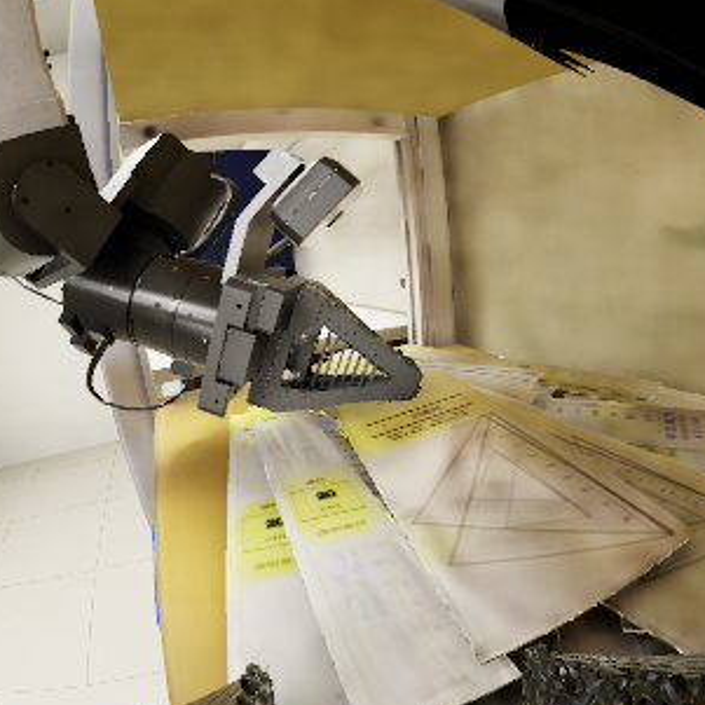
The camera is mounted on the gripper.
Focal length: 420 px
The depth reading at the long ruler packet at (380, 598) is 9.9 cm.
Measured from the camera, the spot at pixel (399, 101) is 33.7 cm away.
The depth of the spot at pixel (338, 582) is 10.8 cm.
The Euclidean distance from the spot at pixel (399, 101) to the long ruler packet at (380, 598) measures 38.0 cm.
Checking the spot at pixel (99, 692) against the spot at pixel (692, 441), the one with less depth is the spot at pixel (692, 441).
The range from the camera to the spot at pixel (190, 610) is 11.1 cm.
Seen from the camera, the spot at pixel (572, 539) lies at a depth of 10.1 cm.
